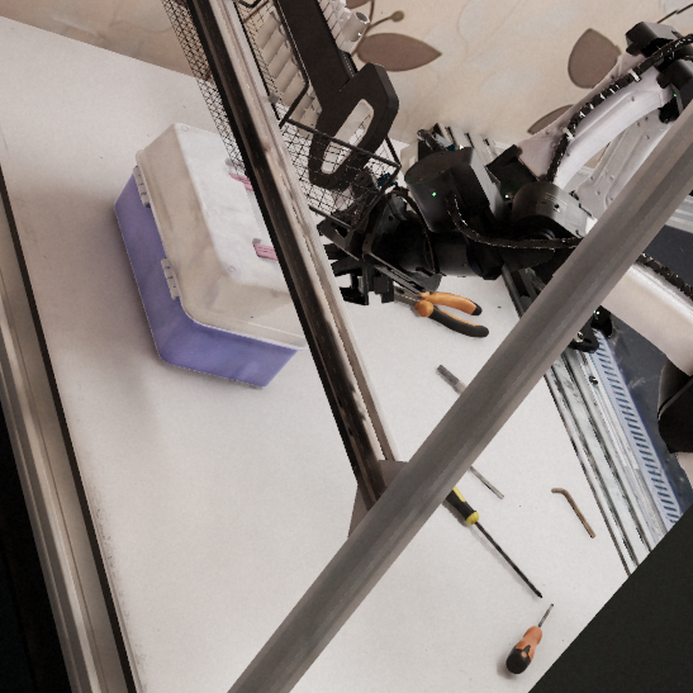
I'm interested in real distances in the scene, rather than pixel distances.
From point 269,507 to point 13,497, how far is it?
0.852 ft

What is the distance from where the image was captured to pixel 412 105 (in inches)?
151.81

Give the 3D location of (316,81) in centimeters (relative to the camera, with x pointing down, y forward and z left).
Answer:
(-25.5, 298.6, 2.9)

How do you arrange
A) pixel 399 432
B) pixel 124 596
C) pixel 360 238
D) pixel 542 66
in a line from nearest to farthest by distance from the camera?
pixel 124 596
pixel 360 238
pixel 399 432
pixel 542 66

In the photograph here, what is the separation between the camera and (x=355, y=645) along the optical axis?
3.027 m

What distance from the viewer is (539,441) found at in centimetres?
347.5

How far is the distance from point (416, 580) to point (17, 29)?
81.4cm

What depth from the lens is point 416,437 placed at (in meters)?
3.346

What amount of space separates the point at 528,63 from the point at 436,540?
0.851 meters

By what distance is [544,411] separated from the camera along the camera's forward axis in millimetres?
3527

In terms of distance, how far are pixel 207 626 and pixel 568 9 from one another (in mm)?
1190

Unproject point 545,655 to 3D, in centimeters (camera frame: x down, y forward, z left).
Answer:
(31.7, 318.6, -20.4)

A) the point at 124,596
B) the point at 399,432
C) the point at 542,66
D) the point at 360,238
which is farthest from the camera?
the point at 542,66

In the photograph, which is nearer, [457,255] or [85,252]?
[457,255]

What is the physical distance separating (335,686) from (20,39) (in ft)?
3.011

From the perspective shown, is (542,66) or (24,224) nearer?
(24,224)

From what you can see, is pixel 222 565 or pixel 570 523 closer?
pixel 222 565

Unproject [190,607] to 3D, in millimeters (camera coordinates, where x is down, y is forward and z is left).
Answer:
(245, 2930, 146)

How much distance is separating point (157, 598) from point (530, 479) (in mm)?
630

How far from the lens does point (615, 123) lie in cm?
334.2

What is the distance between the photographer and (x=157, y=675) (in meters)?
2.834

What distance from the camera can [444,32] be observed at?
3788 millimetres

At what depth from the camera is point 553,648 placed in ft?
10.508
